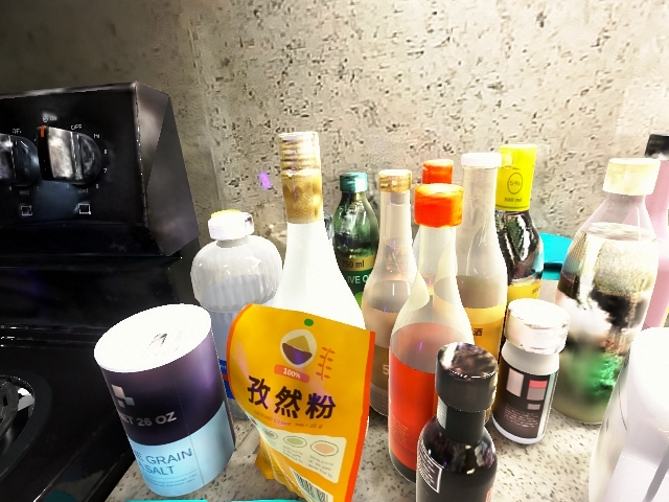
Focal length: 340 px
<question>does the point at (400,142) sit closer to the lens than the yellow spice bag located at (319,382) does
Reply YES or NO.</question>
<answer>NO</answer>
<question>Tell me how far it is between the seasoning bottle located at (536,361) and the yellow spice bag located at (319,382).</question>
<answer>Somewhere around 181 millimetres.</answer>
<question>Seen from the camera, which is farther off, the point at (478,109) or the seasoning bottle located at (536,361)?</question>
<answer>The point at (478,109), I'd say.</answer>
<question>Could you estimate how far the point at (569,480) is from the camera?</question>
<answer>Its depth is about 285 millimetres.</answer>
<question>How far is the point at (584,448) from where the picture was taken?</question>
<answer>The camera is 311 millimetres from the point at (584,448).</answer>
